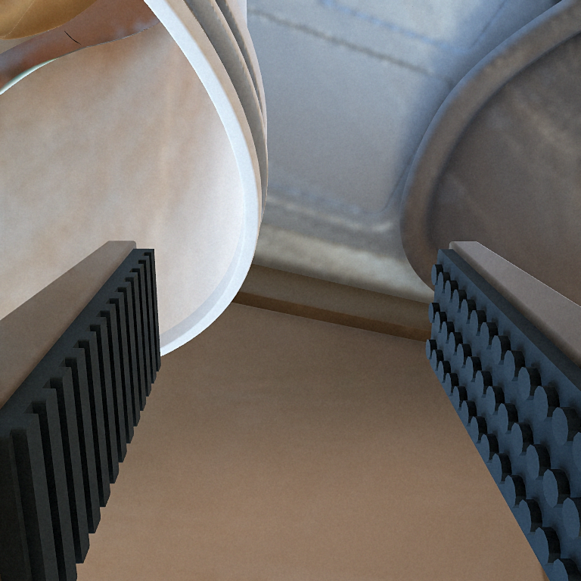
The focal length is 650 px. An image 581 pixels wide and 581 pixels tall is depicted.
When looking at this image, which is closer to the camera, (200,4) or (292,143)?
(200,4)

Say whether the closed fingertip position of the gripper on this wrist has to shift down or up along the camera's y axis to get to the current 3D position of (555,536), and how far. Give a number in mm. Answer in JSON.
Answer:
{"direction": "down", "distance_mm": 19}

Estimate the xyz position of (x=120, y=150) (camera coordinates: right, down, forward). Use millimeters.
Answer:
(-66, -54, 252)

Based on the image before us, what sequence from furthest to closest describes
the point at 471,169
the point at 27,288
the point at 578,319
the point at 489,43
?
the point at 471,169, the point at 489,43, the point at 27,288, the point at 578,319

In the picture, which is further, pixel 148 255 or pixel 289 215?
pixel 289 215

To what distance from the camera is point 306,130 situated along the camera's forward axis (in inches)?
14.89

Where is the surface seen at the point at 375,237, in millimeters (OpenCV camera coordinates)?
(60, -37, 462)

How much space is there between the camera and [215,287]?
0.17 meters

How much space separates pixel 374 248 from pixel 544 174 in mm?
151

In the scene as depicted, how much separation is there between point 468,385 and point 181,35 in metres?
0.07

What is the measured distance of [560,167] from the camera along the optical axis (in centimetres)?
33.7

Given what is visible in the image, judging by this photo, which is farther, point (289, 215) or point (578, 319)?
point (289, 215)

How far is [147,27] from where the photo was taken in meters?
0.26

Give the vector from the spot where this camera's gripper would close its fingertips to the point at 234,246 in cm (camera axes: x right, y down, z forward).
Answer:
(-1.4, -1.3, 5.9)

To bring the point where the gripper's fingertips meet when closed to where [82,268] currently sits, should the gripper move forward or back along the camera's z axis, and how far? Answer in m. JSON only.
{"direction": "back", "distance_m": 0.019}

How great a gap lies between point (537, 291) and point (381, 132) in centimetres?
31.8

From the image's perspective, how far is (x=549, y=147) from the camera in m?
0.33

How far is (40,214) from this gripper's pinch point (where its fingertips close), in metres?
0.17

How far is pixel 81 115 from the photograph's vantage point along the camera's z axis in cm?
26.9

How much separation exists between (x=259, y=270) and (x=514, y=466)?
41.1 centimetres

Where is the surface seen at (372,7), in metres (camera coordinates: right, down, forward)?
(0.039, -0.136, 0.312)

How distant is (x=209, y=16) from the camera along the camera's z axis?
0.11 m

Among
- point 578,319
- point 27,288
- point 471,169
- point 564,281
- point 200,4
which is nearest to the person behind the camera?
point 578,319

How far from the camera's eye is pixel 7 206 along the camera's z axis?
0.24m

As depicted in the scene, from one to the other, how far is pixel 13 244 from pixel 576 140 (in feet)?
0.87

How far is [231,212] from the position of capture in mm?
170

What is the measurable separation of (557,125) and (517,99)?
0.078 ft
